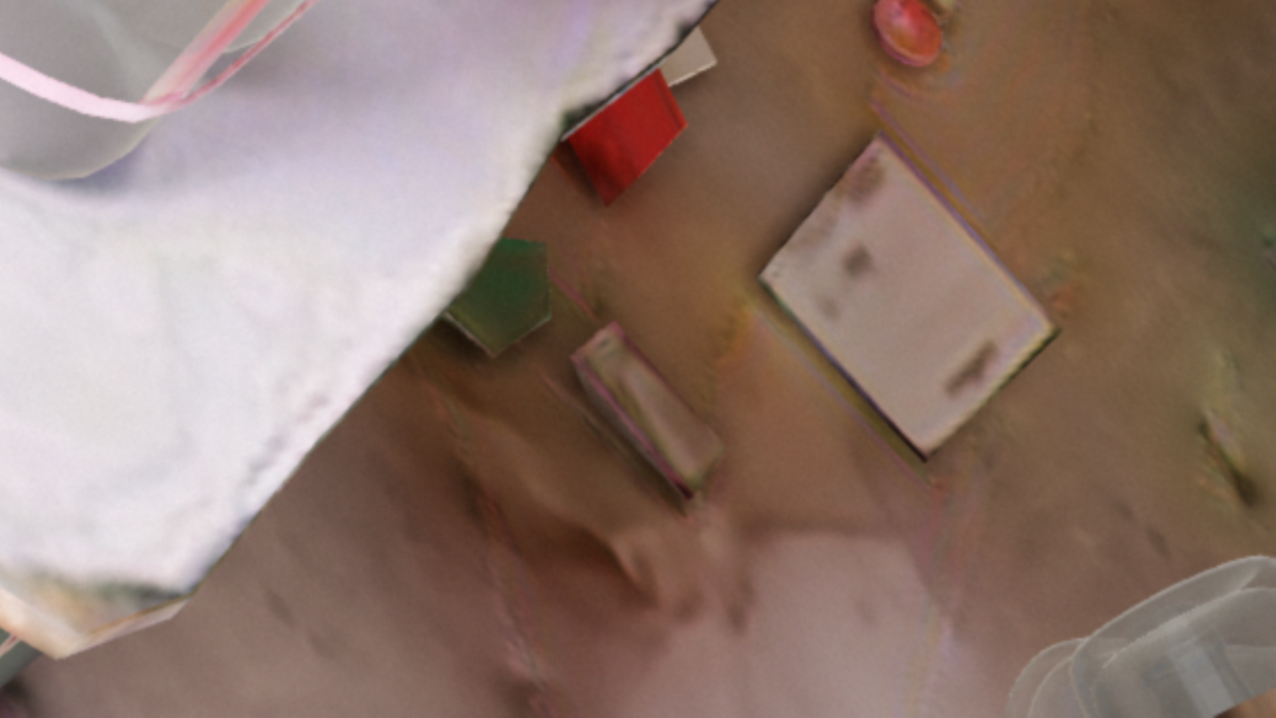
Could you tell me whether the small red disc at pixel (892, 21) would fit into a gap 1.9 centimetres wide? no
Does a 4 centimetres opening suffice to grasp the small rectangular block at pixel (686, 466) across its width? yes
What is the true length of the small rectangular block at pixel (686, 466), not its size in pixels? Report lengths in cm. A rough figure will do. Say it as you would aloud. six centimetres
